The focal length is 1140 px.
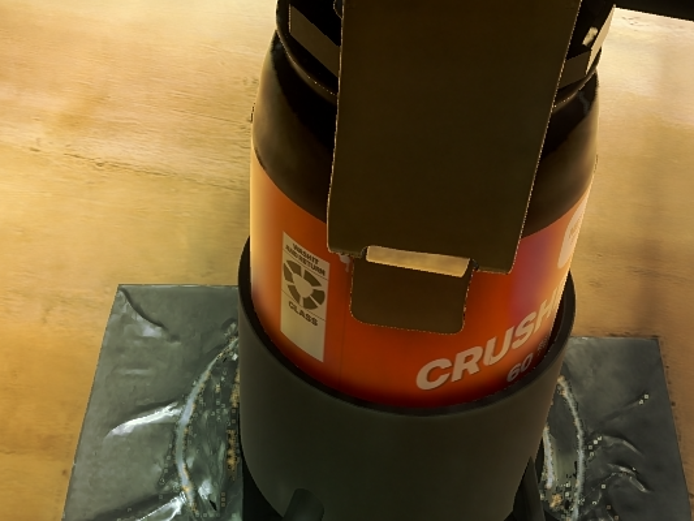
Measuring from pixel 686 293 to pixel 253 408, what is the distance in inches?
6.28

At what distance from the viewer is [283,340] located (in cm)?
24.6

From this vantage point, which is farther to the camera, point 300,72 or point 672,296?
point 672,296

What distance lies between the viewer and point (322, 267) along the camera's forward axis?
22.0 centimetres

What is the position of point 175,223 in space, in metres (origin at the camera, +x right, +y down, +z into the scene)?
(-0.055, -0.012, 0.366)

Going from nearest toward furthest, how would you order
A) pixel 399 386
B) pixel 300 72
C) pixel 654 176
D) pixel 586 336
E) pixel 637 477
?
pixel 300 72, pixel 399 386, pixel 637 477, pixel 586 336, pixel 654 176

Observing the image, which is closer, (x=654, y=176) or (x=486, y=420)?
(x=486, y=420)

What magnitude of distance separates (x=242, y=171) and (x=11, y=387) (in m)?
0.11

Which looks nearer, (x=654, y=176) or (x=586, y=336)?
(x=586, y=336)

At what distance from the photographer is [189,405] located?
31.4 cm

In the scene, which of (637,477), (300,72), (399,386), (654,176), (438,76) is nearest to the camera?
(438,76)

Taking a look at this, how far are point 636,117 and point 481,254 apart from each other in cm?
27.8

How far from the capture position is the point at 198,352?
33.1cm

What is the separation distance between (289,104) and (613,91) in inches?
9.84

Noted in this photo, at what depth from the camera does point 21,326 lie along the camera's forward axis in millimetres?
334

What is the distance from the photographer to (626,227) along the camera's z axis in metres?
0.38

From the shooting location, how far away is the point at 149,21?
44.0cm

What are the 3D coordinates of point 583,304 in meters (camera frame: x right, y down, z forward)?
(0.074, 0.014, 0.354)

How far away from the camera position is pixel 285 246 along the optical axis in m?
0.23

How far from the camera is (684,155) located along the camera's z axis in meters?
0.41

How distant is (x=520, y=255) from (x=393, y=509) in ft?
0.26

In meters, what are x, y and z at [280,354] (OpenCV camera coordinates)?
(-0.014, 0.021, 0.248)

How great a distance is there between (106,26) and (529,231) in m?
0.27
